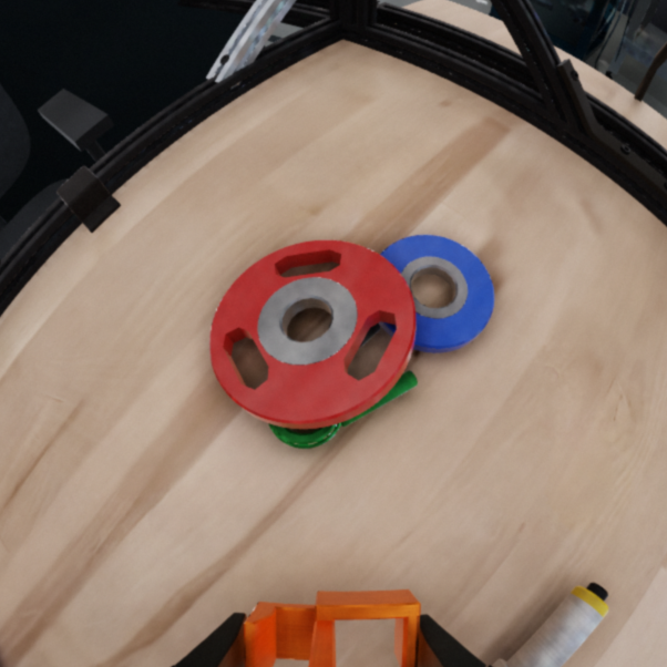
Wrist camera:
The distance separating the blue plate at [473, 308] and the hook at [283, 630] is roughly 160 mm.
The distance from the camera to the blue plate at [473, 308] comes out to 182 mm.
The direct distance between the bar at [556, 648] and pixel [286, 103] works out to 366 mm.
The hook at [283, 630] lies at roughly 99 mm from the camera.
